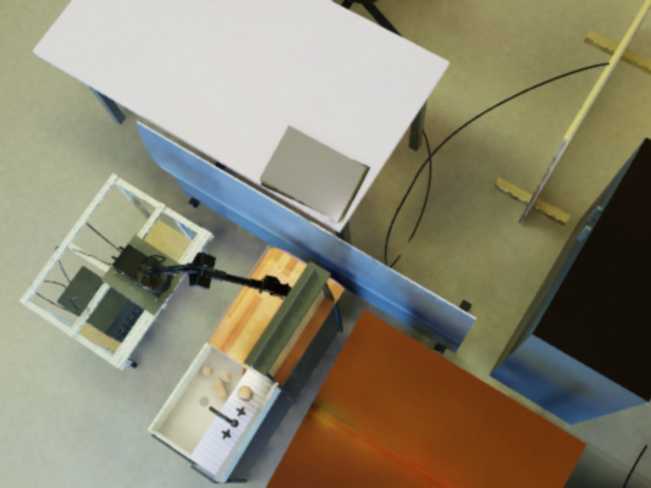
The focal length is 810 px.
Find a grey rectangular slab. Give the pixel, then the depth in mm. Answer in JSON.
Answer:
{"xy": [307, 167], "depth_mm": 2654}

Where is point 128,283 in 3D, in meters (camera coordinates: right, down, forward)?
(-0.656, 0.132, 2.690)

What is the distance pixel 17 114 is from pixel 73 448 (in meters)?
1.497

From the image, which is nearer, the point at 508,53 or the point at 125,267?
the point at 125,267

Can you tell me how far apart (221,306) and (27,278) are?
32.95 inches

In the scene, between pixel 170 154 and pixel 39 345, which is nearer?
pixel 170 154

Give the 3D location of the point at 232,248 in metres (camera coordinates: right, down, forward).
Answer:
(-0.384, 0.018, 3.346)

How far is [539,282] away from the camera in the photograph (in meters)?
3.226

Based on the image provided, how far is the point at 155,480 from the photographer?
3.103m

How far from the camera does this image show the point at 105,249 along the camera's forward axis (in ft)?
11.086

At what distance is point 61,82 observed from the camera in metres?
3.616

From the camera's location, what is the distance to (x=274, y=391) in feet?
8.321

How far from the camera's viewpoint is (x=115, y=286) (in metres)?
2.693

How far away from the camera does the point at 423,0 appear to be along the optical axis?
3615 mm

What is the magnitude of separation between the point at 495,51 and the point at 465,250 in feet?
2.980

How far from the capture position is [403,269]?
327.6cm

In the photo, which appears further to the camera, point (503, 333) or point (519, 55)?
point (519, 55)

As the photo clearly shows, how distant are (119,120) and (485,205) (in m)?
1.605
